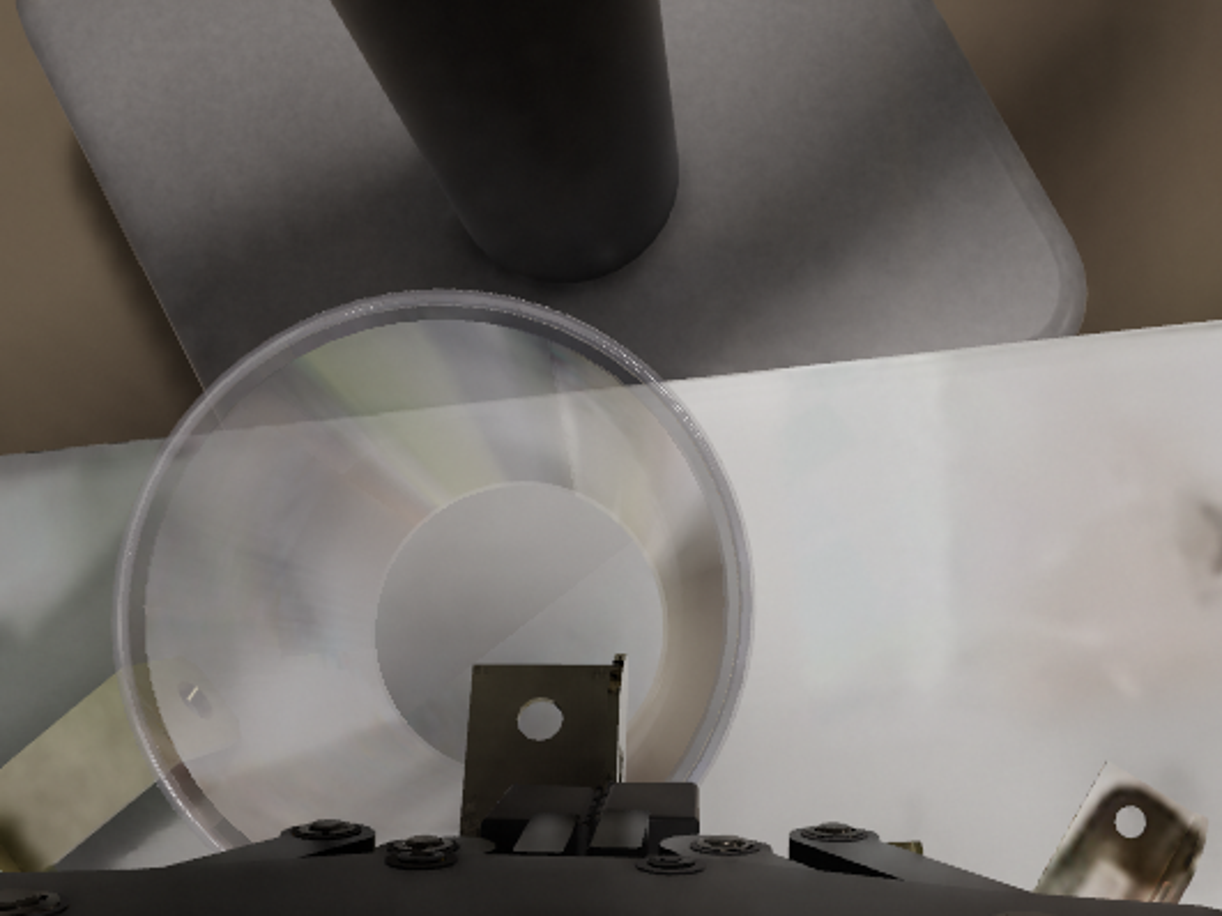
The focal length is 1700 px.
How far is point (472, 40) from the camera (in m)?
0.601
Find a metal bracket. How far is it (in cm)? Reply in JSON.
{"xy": [1170, 855], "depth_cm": 25.3}
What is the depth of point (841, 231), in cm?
96.0
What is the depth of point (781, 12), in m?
0.978
